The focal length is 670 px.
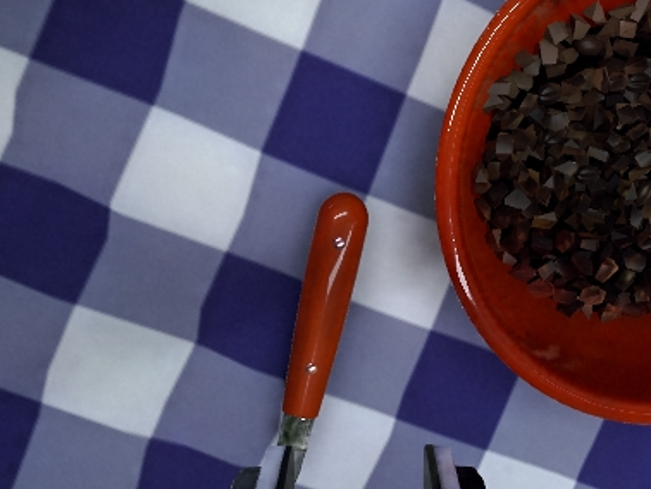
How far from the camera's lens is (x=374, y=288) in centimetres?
26.5

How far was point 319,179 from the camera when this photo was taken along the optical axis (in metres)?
0.256

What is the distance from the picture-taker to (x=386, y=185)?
258mm

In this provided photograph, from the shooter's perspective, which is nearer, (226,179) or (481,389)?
(226,179)

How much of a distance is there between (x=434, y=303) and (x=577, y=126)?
0.087 metres

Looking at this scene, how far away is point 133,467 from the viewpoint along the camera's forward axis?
273mm

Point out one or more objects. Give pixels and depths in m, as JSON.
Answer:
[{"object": "coffee beans", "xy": [589, 266], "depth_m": 0.245}, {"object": "red handled utensil", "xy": [324, 305], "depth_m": 0.253}]

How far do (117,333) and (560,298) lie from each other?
17.0cm

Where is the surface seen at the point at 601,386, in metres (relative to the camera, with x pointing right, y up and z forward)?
(0.094, -0.048, 0.223)

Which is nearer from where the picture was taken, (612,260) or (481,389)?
(612,260)

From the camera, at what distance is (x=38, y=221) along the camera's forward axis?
0.253m

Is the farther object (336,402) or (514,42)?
(336,402)

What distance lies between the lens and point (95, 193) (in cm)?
25.3

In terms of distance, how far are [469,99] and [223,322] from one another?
0.425 feet

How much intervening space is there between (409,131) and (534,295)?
0.079m

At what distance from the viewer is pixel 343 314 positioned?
25.6 cm

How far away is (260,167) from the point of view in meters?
0.254

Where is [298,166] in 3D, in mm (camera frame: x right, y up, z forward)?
(-10, 30, 255)
